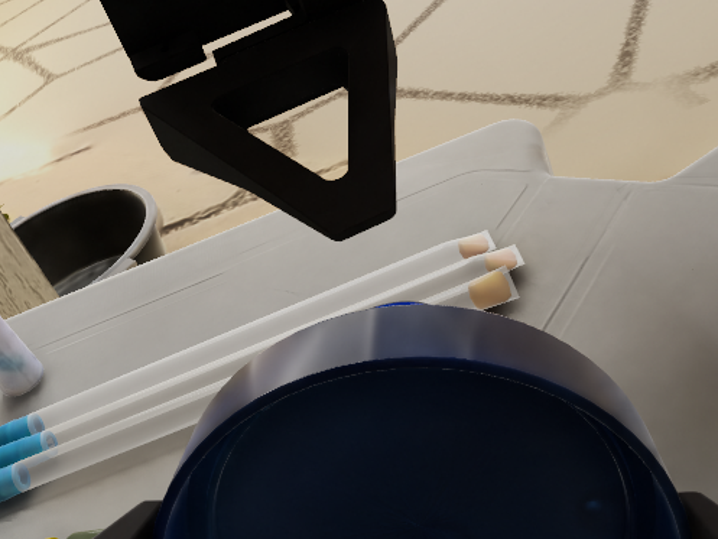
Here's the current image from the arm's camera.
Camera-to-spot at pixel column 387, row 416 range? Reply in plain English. The camera is 109 millimetres from the spot at pixel column 387, row 416.
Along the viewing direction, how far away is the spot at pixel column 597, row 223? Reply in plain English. Depth: 462 millimetres.
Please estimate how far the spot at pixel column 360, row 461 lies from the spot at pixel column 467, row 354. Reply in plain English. They're about 25 millimetres apart.
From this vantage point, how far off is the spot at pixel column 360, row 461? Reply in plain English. About 112 millimetres.
